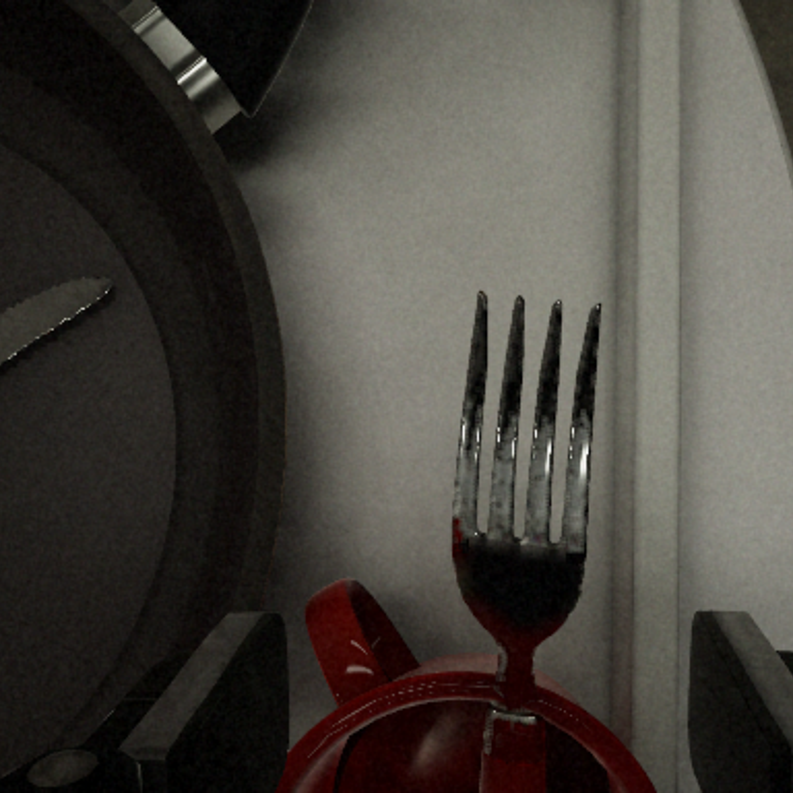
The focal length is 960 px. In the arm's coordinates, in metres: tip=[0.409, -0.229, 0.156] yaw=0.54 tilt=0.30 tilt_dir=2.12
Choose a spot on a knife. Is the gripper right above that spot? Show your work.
Knife: pixel (73, 298)
Going straight down, the gripper lands at: (494, 633)
Offset right in the image ≈ -0.126 m
Offset up in the image ≈ 0.089 m
Image right, in the arm's axes = (cos(yaw), sin(yaw)) = (cos(0.54), sin(0.54)) = (0.858, 0.514)
Image up, in the arm's axes = (-sin(yaw), cos(yaw)) = (-0.514, 0.858)
Move = offset right * image right + offset up * image up = -0.126 * (0.858, 0.514) + 0.089 * (-0.514, 0.858) = (-0.154, 0.012) m
Target = tip + move = (0.409, -0.229) + (-0.154, 0.012) = (0.255, -0.217) m
Distance to move = sqrt((-0.154)^2 + 0.012^2) = 0.154 m
Lined up (within 0.02 m)? 0.154 >= 0.02, so no
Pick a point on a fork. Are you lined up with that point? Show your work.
Fork: pixel (537, 573)
Going straight down, the gripper lands at: (494, 633)
Offset right in the image ≈ 0.008 m
Offset up in the image ≈ 0.013 m
Image right, in the arm's axes = (cos(yaw), sin(yaw)) = (cos(0.54), sin(0.54)) = (0.858, 0.514)
Image up, in the arm's axes = (-sin(yaw), cos(yaw)) = (-0.514, 0.858)
Move = offset right * image right + offset up * image up = 0.008 * (0.858, 0.514) + 0.013 * (-0.514, 0.858) = (0.000, 0.015) m
Target = tip + move = (0.409, -0.229) + (0.000, 0.015) = (0.409, -0.214) m
Distance to move = sqrt(0.000^2 + 0.015^2) = 0.015 m
Lined up (within 0.02 m)? 0.015 < 0.02, so yes
